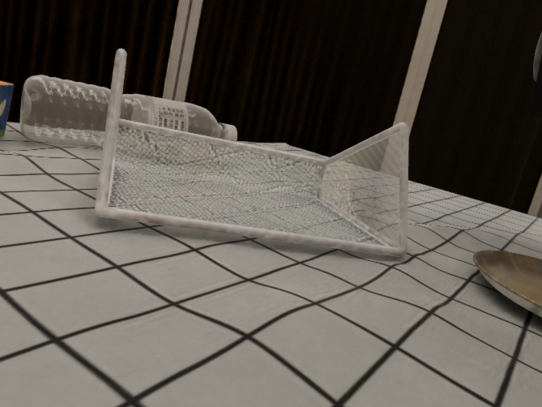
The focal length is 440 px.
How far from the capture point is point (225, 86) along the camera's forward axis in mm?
909

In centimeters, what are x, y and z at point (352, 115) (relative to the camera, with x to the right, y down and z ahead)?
(18.4, -19.8, 98.3)

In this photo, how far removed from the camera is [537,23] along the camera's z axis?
36.66 inches

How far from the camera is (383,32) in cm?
94.5

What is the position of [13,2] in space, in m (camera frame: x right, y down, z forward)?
(-0.486, -0.378, 0.824)

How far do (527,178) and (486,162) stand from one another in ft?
0.328

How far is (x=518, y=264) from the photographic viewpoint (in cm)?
32.9

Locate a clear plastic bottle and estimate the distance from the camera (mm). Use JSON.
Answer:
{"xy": [44, 114], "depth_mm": 380}

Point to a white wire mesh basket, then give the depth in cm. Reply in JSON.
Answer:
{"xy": [266, 192], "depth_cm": 38.9}

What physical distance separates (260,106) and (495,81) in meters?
0.525

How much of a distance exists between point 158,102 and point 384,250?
27.8cm

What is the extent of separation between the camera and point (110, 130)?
239 millimetres

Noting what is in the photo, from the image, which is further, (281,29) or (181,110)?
(281,29)

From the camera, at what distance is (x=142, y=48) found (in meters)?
0.862

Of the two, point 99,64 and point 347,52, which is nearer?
point 99,64

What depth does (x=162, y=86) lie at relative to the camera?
0.887 m

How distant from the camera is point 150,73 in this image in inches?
34.57

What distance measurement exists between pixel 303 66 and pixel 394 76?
0.212 meters

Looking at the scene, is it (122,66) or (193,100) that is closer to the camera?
(122,66)
